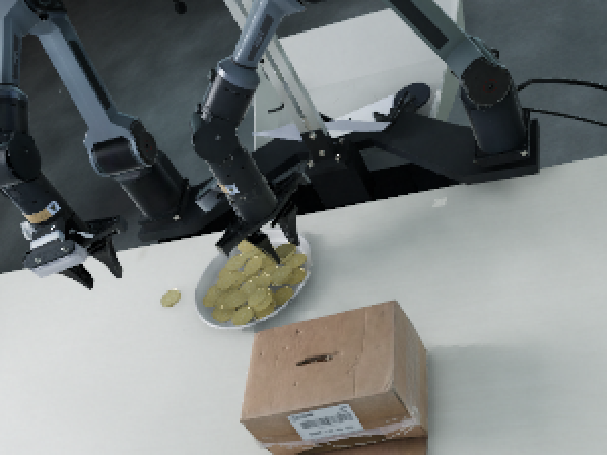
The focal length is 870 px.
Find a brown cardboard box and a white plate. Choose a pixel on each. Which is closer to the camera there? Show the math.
Brown cardboard box: pixel (344, 368), depth ≈ 101.5 cm
White plate: pixel (214, 265), depth ≈ 138.5 cm
Compare the depths: 101.5 < 138.5
Closer to the camera: brown cardboard box
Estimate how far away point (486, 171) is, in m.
1.272
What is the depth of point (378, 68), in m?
1.639
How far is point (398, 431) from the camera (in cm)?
103.6
